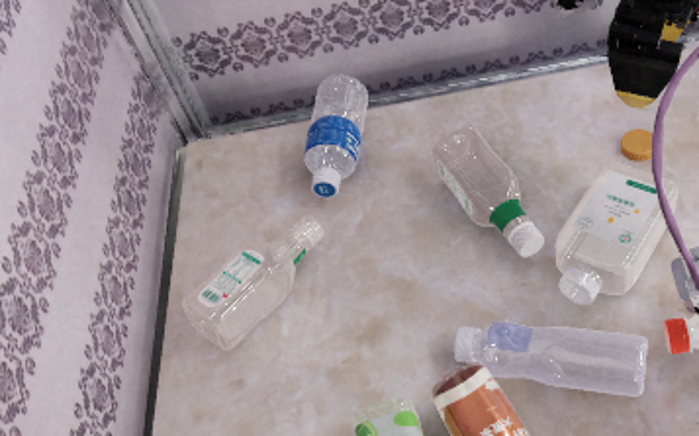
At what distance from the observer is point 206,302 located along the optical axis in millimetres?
832

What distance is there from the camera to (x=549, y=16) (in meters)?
1.060

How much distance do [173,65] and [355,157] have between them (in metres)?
0.291

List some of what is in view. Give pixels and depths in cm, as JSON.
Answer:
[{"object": "brown plastic bottle", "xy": [488, 429], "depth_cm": 67.6}, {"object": "clear bluish plastic bottle", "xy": [543, 364], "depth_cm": 71.9}, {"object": "large clear plastic bottle", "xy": [605, 227], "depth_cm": 78.7}]

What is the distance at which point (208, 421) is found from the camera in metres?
0.814

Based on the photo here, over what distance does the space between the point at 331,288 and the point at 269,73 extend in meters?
0.359

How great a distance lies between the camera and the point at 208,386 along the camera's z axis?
840 mm

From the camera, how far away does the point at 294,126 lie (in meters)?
1.063

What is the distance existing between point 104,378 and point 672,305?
54.1 centimetres

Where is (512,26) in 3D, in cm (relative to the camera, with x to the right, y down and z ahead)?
(21.3, -25.0, 106.9)

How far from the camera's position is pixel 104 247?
85.6 cm

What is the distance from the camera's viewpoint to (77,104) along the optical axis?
0.864 meters

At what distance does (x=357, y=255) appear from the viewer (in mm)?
904

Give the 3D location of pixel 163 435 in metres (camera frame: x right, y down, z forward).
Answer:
(-0.175, 0.208, 0.816)

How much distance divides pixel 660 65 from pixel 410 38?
0.452 meters
